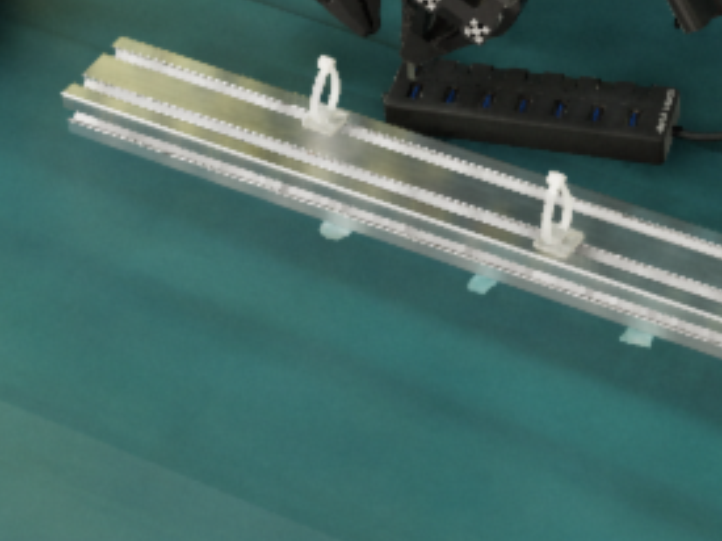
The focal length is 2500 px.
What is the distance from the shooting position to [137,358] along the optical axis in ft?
4.31

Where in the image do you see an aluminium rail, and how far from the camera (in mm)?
[300,172], 1365 mm

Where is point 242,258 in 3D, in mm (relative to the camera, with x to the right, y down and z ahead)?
(-64, -6, 1362)

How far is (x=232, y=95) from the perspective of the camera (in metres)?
1.43

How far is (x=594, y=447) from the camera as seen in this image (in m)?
1.24

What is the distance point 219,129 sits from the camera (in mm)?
1410

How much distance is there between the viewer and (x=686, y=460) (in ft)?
4.02

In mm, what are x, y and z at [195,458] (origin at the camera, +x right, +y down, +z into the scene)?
(-82, 94, 1257)

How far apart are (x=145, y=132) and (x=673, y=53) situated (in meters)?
0.31

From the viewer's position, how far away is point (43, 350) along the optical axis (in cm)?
132.3

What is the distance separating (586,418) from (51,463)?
26.9cm

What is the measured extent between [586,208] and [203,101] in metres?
0.23

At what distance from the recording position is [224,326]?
1324mm

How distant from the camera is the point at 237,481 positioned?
1242 mm

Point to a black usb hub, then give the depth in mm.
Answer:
(655, 111), 1393 mm
